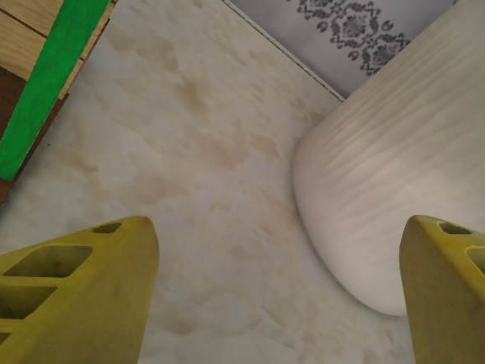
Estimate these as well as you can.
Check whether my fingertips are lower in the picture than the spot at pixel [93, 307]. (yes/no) No.
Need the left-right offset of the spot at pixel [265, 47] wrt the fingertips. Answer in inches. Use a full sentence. The lateral shift required before the jaws line up with the spot at pixel [265, 47] is 1.0 inches left.
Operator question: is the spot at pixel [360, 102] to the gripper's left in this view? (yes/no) no
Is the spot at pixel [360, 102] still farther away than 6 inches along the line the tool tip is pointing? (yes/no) yes
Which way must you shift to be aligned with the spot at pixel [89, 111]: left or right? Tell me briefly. The spot at pixel [89, 111] lies to the gripper's left.
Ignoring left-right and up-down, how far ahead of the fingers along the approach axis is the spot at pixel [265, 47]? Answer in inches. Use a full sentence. The along-axis distance from the fingertips to the spot at pixel [265, 47] works out to 16.2 inches.
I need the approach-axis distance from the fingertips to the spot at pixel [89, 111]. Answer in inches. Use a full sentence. Along the tool axis, the spot at pixel [89, 111] sits beyond the tool tip by 6.8 inches.
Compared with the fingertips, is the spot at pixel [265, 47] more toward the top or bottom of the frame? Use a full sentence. The spot at pixel [265, 47] is nearer the top of the frame than the fingertips.
